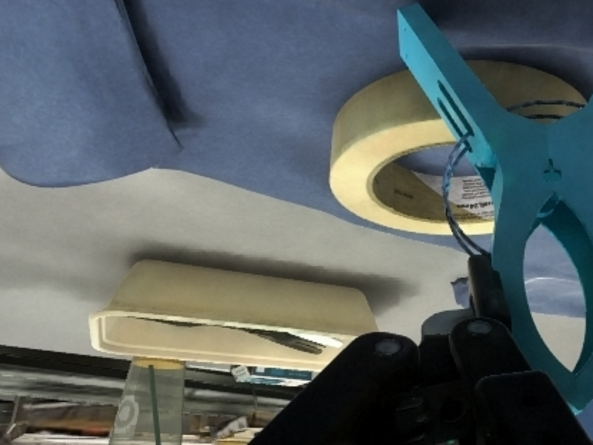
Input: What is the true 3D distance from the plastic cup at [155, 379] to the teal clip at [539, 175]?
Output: 72.6 cm
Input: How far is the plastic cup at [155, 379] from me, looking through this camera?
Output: 81.1 cm
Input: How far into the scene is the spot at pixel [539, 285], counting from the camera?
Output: 45.0 cm
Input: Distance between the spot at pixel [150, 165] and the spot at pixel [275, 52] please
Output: 8.0 cm
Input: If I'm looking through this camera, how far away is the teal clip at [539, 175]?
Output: 15.5 cm
